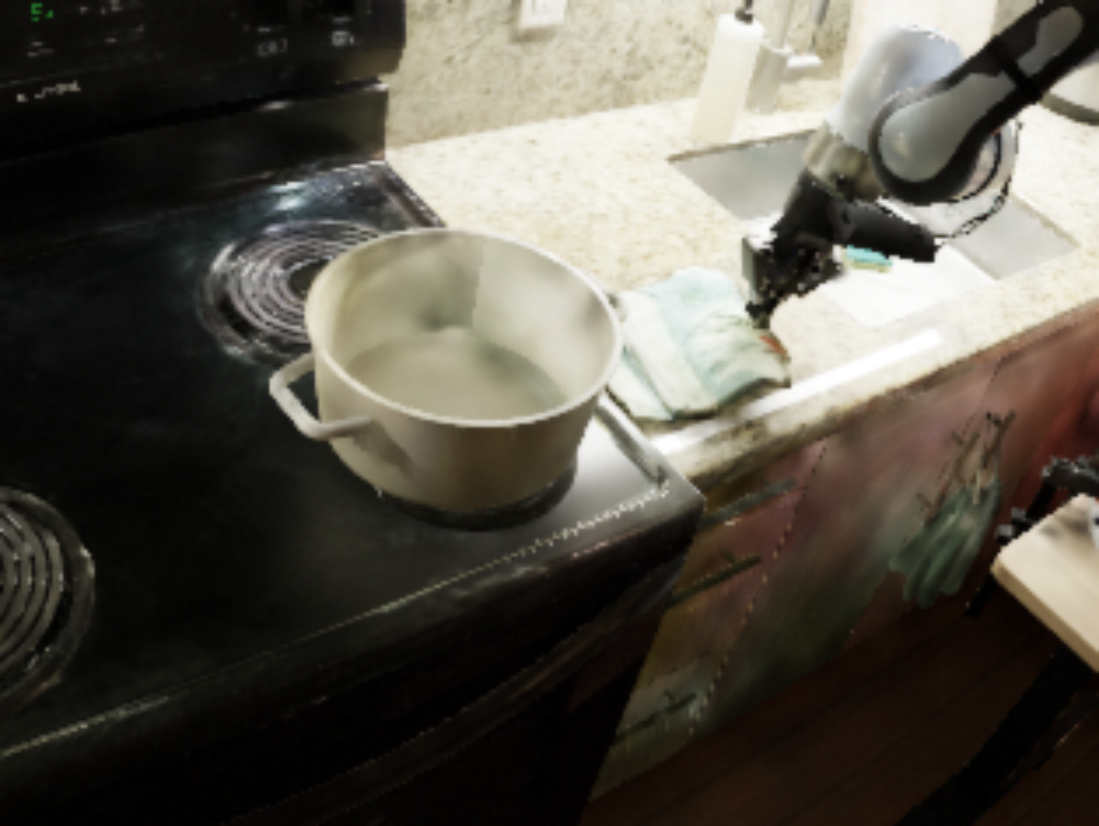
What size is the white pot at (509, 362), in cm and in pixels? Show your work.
Actual size: about 23.8 cm
Edge pixels: (308, 296), (587, 429)
Size in pixels = sqrt((587 - 308)^2 + (429 - 296)^2) = 309 px
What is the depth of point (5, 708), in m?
0.650
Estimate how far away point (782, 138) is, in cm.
163.1
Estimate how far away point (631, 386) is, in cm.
110.0
